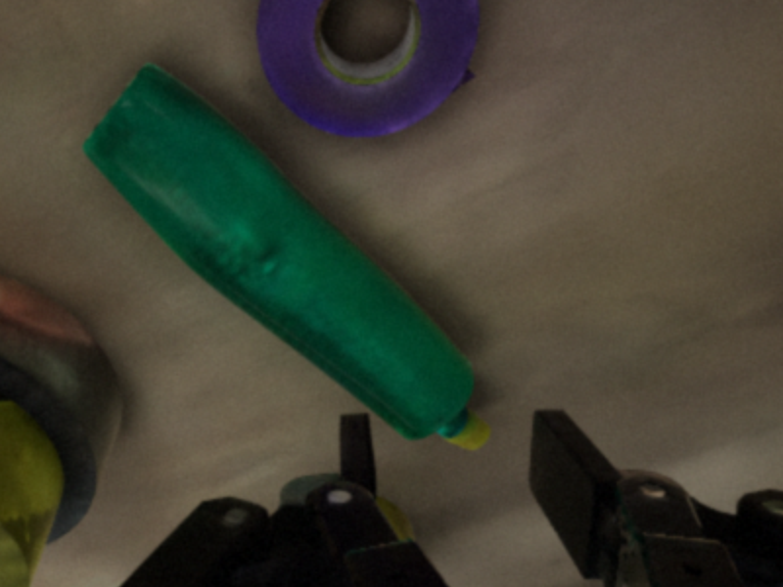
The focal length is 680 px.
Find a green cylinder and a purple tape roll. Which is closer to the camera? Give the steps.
Green cylinder: pixel (300, 255), depth: about 25.5 cm
Purple tape roll: pixel (302, 59), depth: about 22.3 cm
Depths: 22.3 < 25.5
Closer to the camera: purple tape roll
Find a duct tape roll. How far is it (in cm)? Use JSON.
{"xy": [81, 421], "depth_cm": 28.4}
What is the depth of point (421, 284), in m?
0.298
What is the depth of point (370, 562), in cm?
9.4
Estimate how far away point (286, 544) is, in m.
0.117
